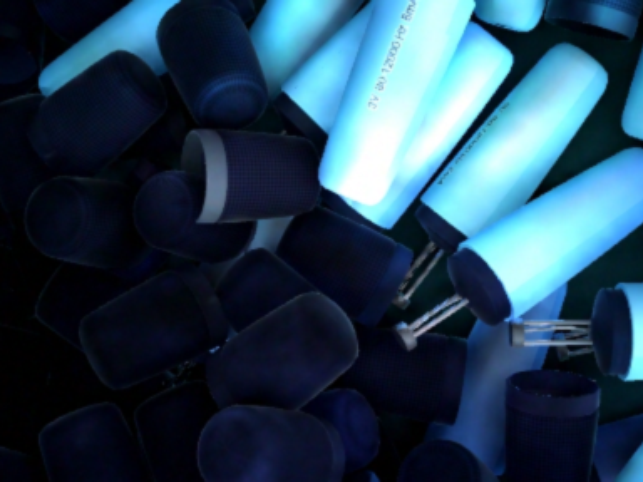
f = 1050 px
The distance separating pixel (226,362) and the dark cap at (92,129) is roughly 107 mm.
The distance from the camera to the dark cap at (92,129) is 409 mm.
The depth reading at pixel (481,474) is 374 mm.
